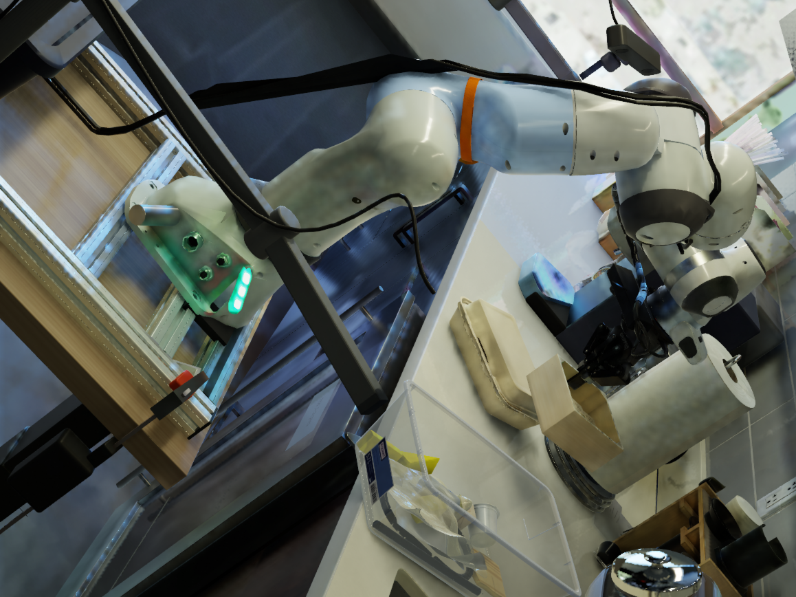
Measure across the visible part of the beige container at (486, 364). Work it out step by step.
True size ≈ 22.5 cm
Edge pixels: (473, 301), (526, 428)
Size in the image = √((526 - 473)² + (428 - 301)²) = 138 px
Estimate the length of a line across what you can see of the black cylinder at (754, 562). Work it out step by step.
True size ≈ 6.7 cm
Edge pixels: (738, 538), (764, 576)
Size in the image = √((764 - 738)² + (576 - 538)²) = 46 px
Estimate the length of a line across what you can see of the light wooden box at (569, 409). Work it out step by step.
True size ≈ 18.8 cm
Edge pixels: (527, 374), (620, 453)
Size in the image = √((620 - 527)² + (453 - 374)²) = 122 px
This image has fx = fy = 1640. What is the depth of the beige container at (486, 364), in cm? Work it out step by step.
Distance = focal length × true size / size in the image = 1640 × 22.5 / 138 = 267.4 cm
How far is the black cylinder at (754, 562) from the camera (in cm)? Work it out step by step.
Distance = focal length × true size / size in the image = 1640 × 6.7 / 46 = 238.9 cm
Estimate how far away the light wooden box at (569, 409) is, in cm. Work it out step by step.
Distance = focal length × true size / size in the image = 1640 × 18.8 / 122 = 252.7 cm
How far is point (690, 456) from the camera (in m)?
3.149
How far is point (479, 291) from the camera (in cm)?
296.9
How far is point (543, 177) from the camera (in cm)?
386.5
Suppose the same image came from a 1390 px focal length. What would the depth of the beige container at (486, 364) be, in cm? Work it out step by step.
Distance = focal length × true size / size in the image = 1390 × 22.5 / 138 = 226.6 cm
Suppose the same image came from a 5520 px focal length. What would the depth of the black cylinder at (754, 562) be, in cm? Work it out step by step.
Distance = focal length × true size / size in the image = 5520 × 6.7 / 46 = 804.0 cm
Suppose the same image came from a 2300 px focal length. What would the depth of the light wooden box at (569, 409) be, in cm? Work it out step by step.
Distance = focal length × true size / size in the image = 2300 × 18.8 / 122 = 354.4 cm
